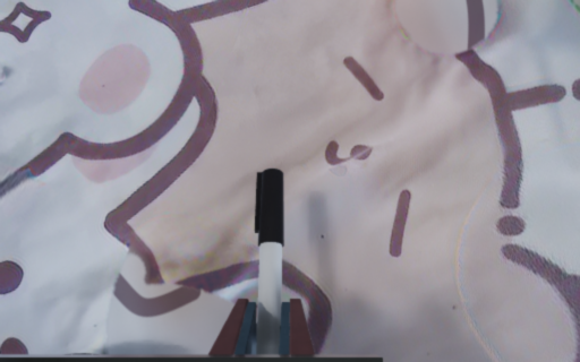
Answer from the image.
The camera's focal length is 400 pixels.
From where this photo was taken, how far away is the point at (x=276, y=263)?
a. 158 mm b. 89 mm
a
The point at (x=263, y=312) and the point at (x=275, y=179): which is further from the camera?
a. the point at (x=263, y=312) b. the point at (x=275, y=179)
b
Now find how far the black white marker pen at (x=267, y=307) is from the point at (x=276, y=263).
17 mm
